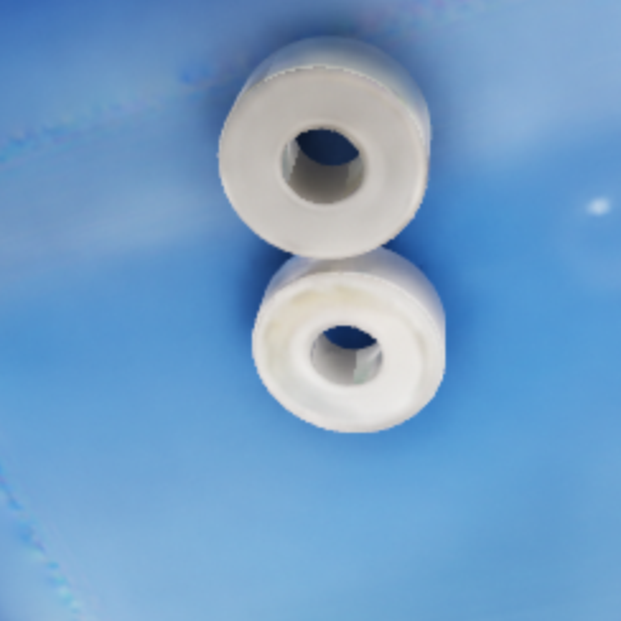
> Distance of the thick white ring near (x=405, y=319) from the lens? I need it in metres. Return JSON.
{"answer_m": 0.200}
> Estimate the distance between the camera and the spot at pixel (x=148, y=380). I need it in metres. Return JSON.
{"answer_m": 0.232}
> Is the spot at pixel (x=128, y=16) set back farther from the camera than the spot at pixel (x=314, y=467)? Return JSON.
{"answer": false}
> Report the depth value at the spot at pixel (x=260, y=197). I need it in metres. Return JSON.
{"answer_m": 0.186}
